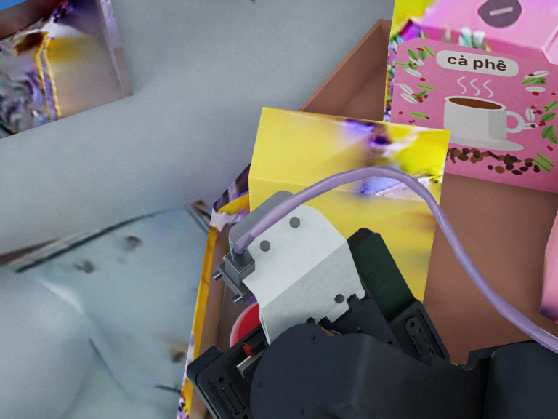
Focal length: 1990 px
Query: What's the distance from my viewpoint to the spot at x=530, y=236?
Result: 50.9in
Query: When you look at this photo, can you tell me which of the two, the spot at x=456, y=408 or the spot at x=524, y=270, is positioned farther away from the camera that took it?
Result: the spot at x=524, y=270
Query: Tell me which of the spot at x=468, y=406 and the spot at x=542, y=41 is more distant from the lens.
Result: the spot at x=542, y=41
Query: distance from camera to the spot at x=486, y=138?
Result: 49.4in
Query: what's the real distance the spot at x=486, y=138 to the spot at x=530, y=236
Result: 3.1in
